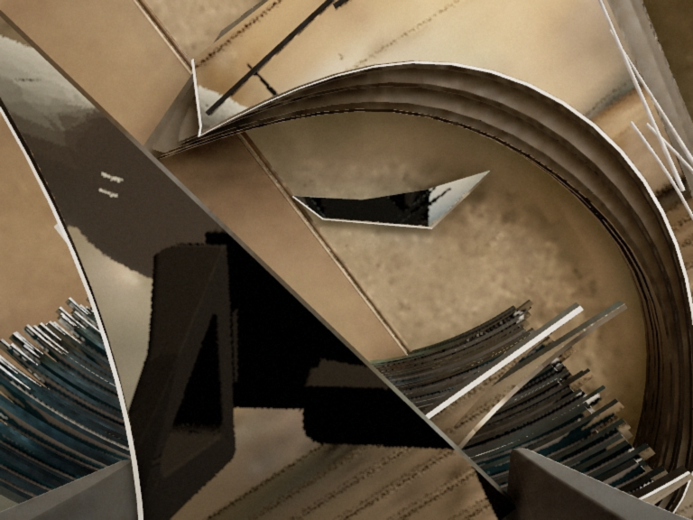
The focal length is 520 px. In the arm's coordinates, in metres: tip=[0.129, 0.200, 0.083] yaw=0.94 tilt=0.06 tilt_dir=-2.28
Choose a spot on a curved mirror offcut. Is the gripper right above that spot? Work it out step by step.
Curved mirror offcut: pixel (448, 408)
Spot straight below the gripper: (357, 261)
Error right in the image: about 0.027 m
Error up in the image: about 0.000 m
Image right, in the arm's axes = (cos(yaw), sin(yaw)) = (cos(0.94), sin(0.94)) = (0.590, 0.808)
Image up, in the arm's axes = (-sin(yaw), cos(yaw)) = (-0.808, 0.590)
Move = error right * image right + error up * image up = 0.027 * (0.590, 0.808) + 0.000 * (-0.808, 0.590) = (0.016, 0.022) m
Target = tip + move = (0.129, 0.200) + (0.016, 0.022) = (0.145, 0.222) m
Distance to move = sqrt(0.016^2 + 0.022^2) = 0.027 m
Lined up (within 0.02 m)? 0.027 >= 0.02, so no
